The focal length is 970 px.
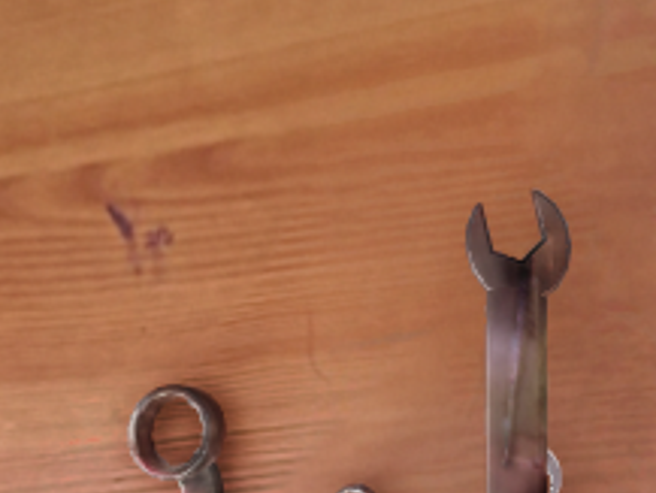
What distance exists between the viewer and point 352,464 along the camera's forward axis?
0.951ft

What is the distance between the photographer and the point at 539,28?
0.273 m

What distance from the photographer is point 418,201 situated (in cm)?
28.4

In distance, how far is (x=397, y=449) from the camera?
0.285 metres

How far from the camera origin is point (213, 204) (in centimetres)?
30.8

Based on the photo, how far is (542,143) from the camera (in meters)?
0.272

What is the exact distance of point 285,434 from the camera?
0.298 m

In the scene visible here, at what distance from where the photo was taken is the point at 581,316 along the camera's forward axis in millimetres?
266

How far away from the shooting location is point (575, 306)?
267 mm
